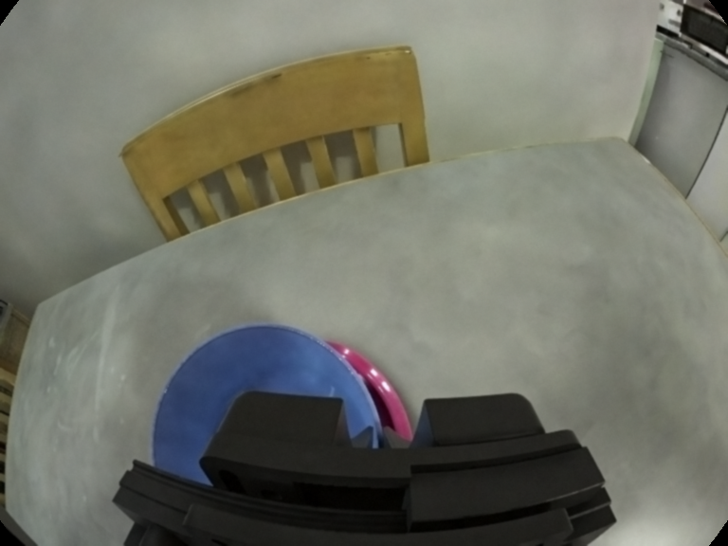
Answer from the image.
Input: What depth would a depth sensor at the camera report for the wooden chair located at (226, 129)?
Output: 34.0cm
Input: Find which of the spot at pixel (197, 356) and the spot at pixel (233, 511) lies farther from the camera.
Output: The spot at pixel (197, 356)
Input: Which of these is closer to the viewer: the spot at pixel (582, 275) or the spot at pixel (327, 423)?
Output: The spot at pixel (327, 423)
Input: How far is the wooden chair located at (226, 129) located from the spot at pixel (543, 383)?
Output: 44.4cm
Input: depth of the spot at pixel (699, 310)
Output: 17.6cm
Input: Any idea how far the spot at pixel (582, 275) is from the spot at pixel (197, 356)?
Output: 32.5cm
